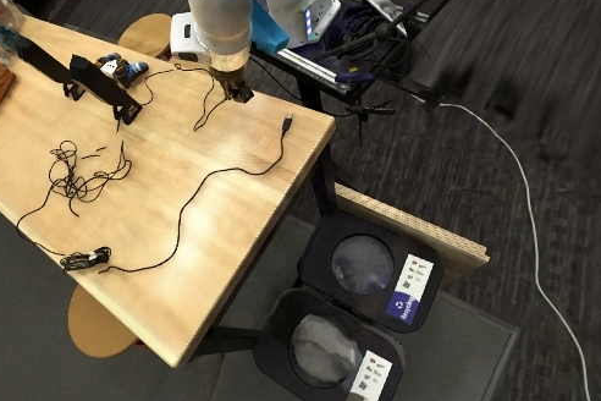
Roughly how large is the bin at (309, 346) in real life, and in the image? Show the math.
True size: about 22.4 cm
Edges: (322, 312), (322, 387)
Apparent size = 387 - 312 = 75 px
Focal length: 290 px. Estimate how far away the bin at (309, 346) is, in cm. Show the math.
Depth = focal length * true size / apparent size = 290 * 22.4 / 75 = 86.6 cm
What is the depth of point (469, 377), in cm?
120.4
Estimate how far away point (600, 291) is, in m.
1.19
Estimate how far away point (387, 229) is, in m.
0.97
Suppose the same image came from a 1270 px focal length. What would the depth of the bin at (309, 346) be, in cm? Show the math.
Depth = focal length * true size / apparent size = 1270 * 22.4 / 75 = 379.3 cm
